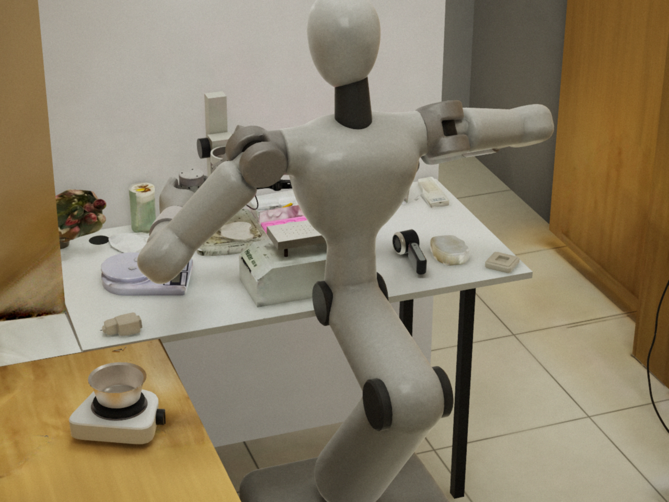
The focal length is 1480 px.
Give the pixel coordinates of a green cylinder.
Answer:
(138, 213)

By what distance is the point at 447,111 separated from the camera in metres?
3.249

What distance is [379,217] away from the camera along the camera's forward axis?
3254mm

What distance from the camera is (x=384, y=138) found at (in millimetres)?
3165

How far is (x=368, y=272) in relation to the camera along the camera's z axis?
332.3 cm

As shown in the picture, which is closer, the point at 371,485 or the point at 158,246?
the point at 158,246

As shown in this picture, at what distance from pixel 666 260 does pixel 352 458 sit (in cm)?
158.8

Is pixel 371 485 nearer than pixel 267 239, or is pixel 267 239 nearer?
pixel 371 485

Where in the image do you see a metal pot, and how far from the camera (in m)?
(111,388), 3.050 m

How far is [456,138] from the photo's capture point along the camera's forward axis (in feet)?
10.635

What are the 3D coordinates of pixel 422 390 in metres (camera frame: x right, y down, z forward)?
(0.183, 0.291, 3.080)

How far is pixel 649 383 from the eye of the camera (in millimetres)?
4498

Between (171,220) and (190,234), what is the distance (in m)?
0.066

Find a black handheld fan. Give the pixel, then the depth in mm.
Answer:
(411, 242), 3721 mm

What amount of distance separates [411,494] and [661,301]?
1.176m

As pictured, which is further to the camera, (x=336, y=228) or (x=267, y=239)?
(x=267, y=239)

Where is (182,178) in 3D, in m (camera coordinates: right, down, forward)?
(-0.358, -0.170, 3.468)

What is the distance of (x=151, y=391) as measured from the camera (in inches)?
121.13

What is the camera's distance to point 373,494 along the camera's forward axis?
3.475 metres

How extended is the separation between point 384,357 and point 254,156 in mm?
510
